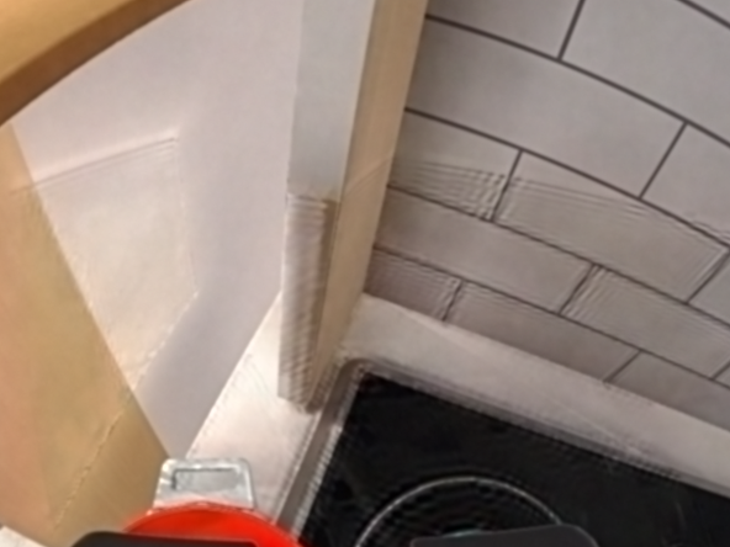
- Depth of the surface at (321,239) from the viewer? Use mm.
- about 140mm
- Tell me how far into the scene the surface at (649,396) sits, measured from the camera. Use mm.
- about 250mm
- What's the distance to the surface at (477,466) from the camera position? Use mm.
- about 204mm
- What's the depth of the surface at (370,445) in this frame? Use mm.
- about 203mm
